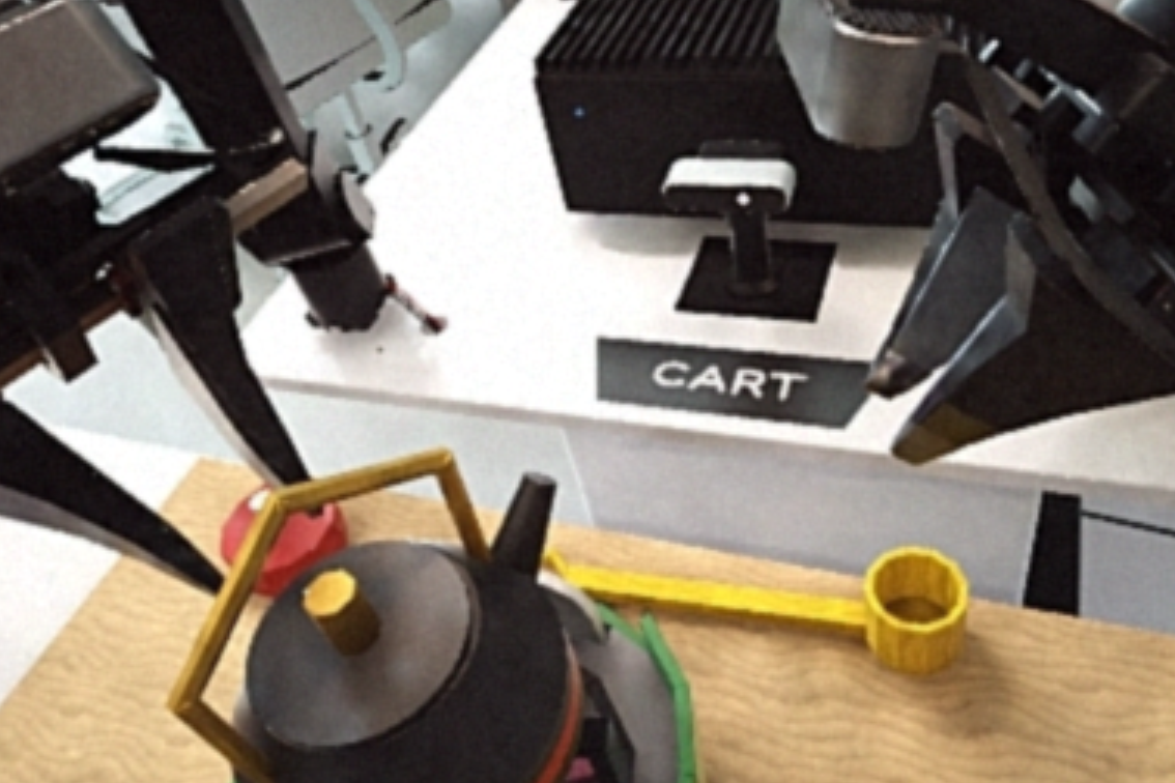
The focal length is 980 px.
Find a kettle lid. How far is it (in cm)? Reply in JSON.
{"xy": [374, 675], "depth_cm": 25.1}
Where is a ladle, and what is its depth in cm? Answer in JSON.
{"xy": [918, 595], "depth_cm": 41.2}
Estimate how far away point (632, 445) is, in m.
0.871
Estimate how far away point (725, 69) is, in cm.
66.1
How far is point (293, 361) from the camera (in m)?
0.729
